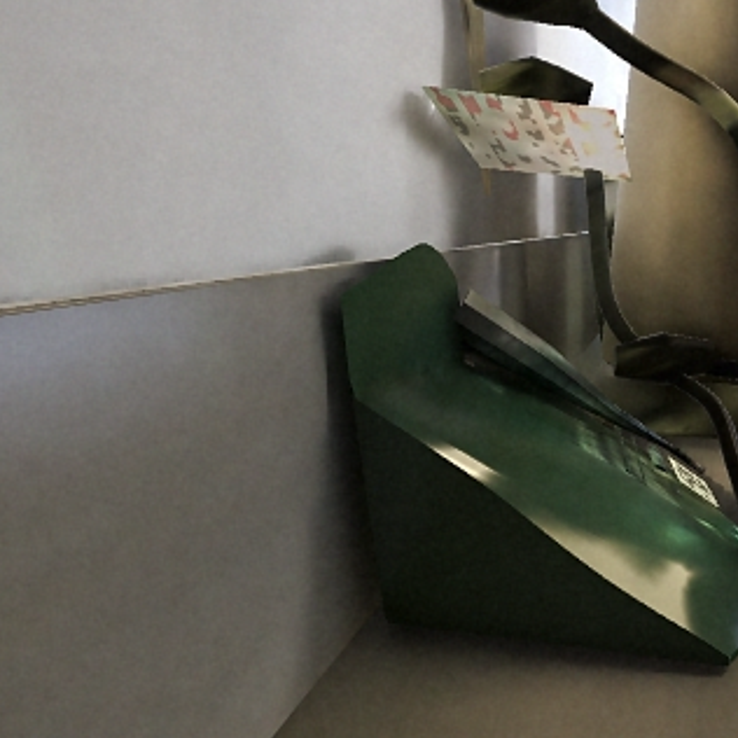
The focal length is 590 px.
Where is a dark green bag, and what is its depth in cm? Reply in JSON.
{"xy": [503, 482], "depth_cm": 14.6}
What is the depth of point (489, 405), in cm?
18.5
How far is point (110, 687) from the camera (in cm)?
9.4
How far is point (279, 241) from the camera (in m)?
0.16
